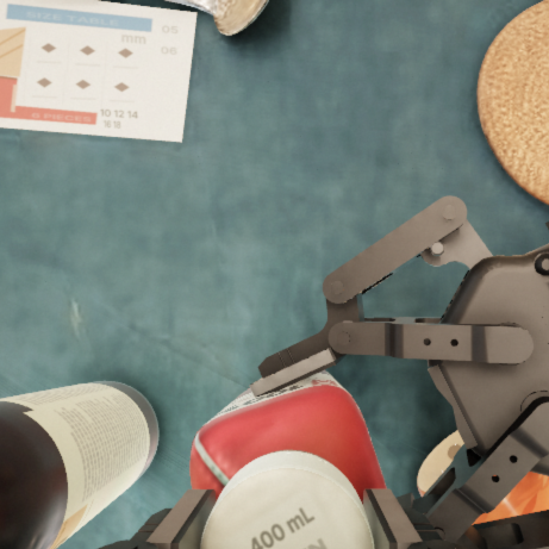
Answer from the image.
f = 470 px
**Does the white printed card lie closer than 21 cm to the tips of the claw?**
no

